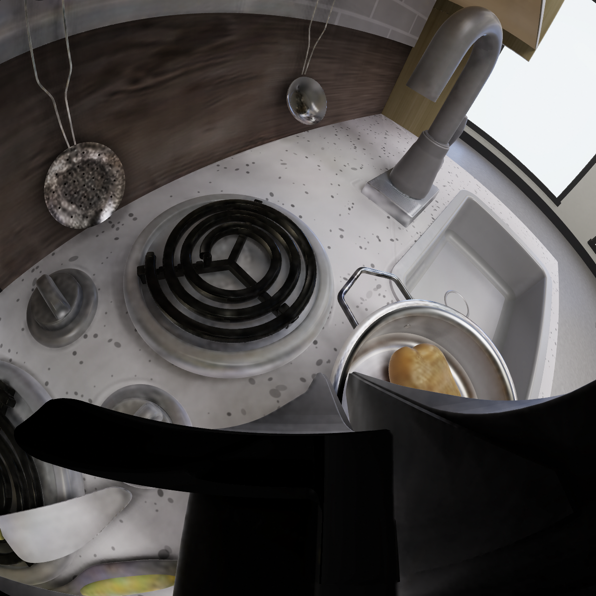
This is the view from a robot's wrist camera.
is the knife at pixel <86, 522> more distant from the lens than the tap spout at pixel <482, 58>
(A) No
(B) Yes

(A)

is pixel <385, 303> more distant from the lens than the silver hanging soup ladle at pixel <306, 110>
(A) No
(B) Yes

(A)

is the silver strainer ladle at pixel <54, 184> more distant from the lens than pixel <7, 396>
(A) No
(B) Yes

(B)

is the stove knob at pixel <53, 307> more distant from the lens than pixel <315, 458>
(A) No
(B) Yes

(B)

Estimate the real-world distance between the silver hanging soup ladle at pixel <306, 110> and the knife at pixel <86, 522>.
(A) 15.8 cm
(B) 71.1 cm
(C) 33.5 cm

(C)

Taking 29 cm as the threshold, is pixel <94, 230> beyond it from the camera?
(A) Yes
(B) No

(B)

